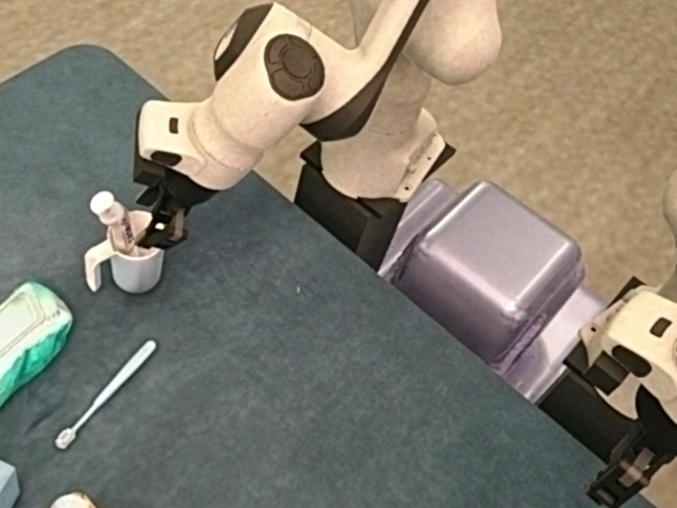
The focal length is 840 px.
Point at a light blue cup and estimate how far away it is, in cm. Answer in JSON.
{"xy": [144, 276], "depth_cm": 116.3}
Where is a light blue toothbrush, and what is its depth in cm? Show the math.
Position in the image: (146, 349)
Edge pixels: (57, 446), (152, 342)
Size in pixels = sqrt((152 - 57)**2 + (446 - 342)**2) = 141 px
Actual size ~ 18.5 cm
Distance = focal length * actual size / size in pixels = 840 * 18.5 / 141 = 110.2 cm
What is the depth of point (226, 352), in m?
1.160
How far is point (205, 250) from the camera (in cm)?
125.9
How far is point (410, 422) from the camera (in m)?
1.118
